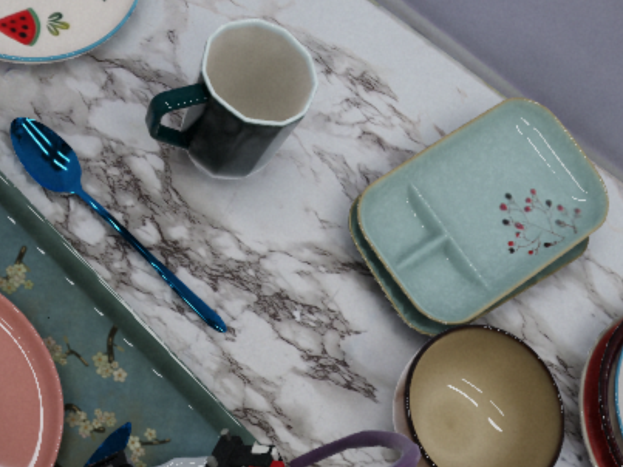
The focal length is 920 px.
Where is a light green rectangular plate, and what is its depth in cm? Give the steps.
Position in the image: (442, 245)
Edge pixels: (436, 140), (531, 277)
Apparent span = √((531 - 436)² + (277 - 140)²) = 167 px
True span ≈ 13.6 cm
Distance = focal length × true span / apparent span = 920 × 13.6 / 167 = 74.9 cm
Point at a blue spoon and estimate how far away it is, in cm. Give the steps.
Position in the image: (59, 166)
Edge pixels: (11, 122), (220, 332)
Apparent span = √((220 - 11)² + (332 - 122)²) = 296 px
True span ≈ 22.1 cm
Distance = focal length × true span / apparent span = 920 × 22.1 / 296 = 68.7 cm
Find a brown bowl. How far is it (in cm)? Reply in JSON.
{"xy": [484, 413], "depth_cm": 73.3}
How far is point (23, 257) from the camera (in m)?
0.672
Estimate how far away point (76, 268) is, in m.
0.671
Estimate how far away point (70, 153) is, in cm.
70.4
